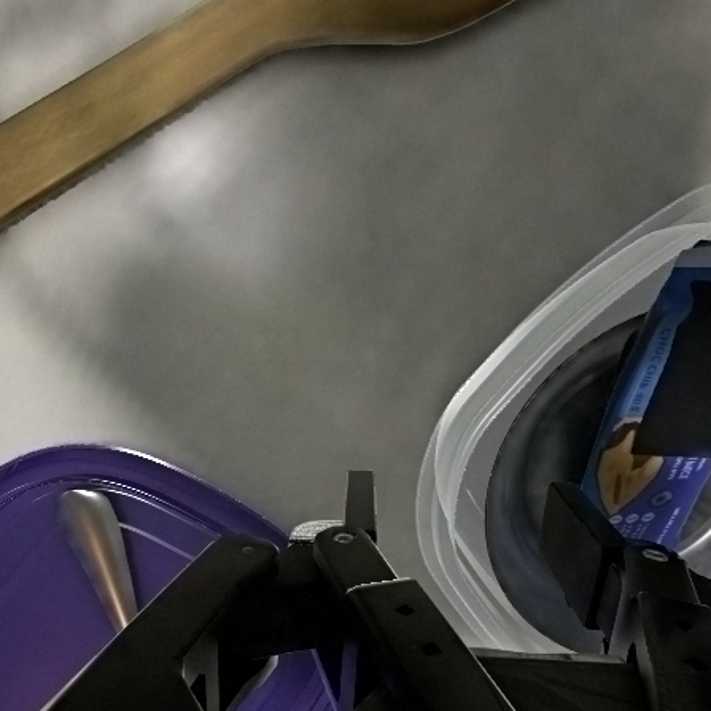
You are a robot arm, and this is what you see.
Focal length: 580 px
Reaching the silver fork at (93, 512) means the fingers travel 12.1 cm to the left, 2.0 cm down and 3.3 cm forward.
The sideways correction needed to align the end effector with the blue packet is 6.6 cm to the right.
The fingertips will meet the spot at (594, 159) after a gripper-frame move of 5.0 cm to the right, 9.6 cm up and 5.9 cm forward.
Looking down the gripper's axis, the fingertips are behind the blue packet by 1.9 cm.
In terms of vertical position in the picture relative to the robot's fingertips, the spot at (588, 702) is further down.
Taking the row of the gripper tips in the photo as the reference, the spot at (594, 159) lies above it.
